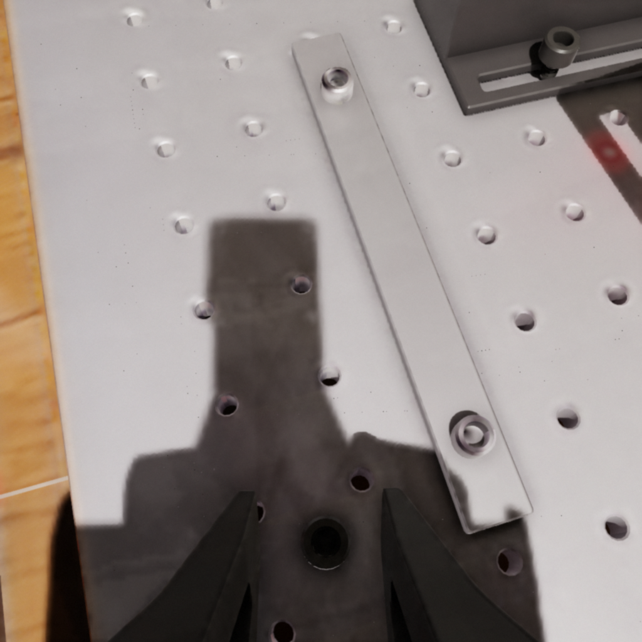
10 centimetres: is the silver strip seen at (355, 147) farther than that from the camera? yes
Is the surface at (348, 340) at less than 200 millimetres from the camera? yes
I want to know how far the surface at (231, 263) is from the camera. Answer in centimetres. About 16.3 centimetres.
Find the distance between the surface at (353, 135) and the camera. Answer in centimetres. Approximately 17.3 centimetres.
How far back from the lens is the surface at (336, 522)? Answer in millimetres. The depth is 124 millimetres.
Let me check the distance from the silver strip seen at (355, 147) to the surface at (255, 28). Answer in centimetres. Estimated: 5.6 centimetres.
